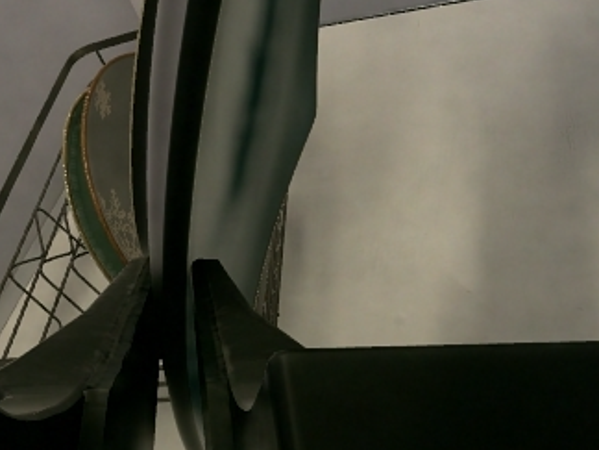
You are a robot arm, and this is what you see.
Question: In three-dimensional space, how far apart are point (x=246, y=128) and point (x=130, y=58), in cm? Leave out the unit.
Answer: 29.2

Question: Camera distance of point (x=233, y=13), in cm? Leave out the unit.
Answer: 16.0

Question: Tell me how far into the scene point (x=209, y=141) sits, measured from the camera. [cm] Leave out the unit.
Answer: 16.1

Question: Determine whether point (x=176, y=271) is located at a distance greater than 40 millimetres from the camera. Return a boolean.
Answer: True

